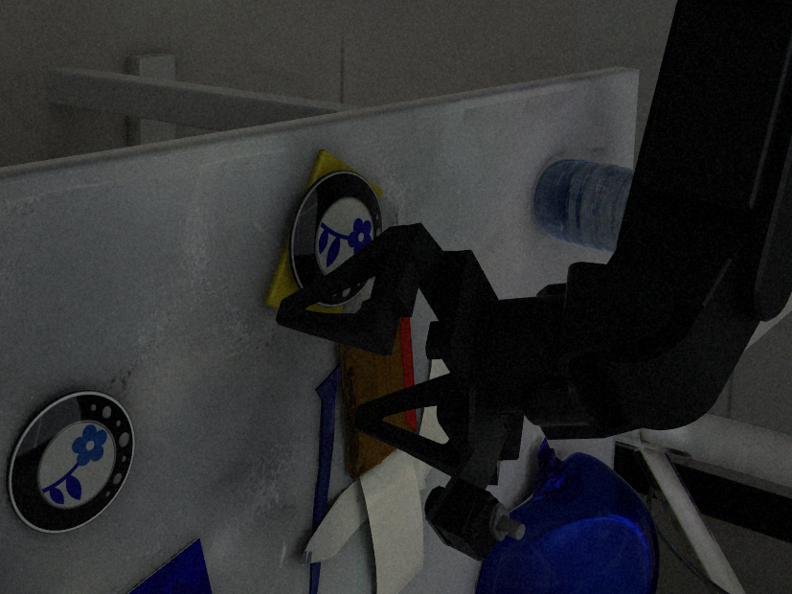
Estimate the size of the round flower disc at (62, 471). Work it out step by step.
True size: about 7.4 cm
Edge pixels: (27, 525), (113, 396)
Size in the image = sqrt((113 - 27)^2 + (525 - 396)^2) = 155 px
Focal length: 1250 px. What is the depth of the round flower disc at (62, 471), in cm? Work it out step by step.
Depth = focal length * true size / size in the image = 1250 * 7.4 / 155 = 59.7 cm
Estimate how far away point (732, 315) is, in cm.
59.9
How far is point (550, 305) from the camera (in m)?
0.61
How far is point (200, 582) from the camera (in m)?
0.72
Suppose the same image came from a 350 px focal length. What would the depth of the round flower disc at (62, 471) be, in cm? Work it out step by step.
Depth = focal length * true size / size in the image = 350 * 7.4 / 155 = 16.7 cm
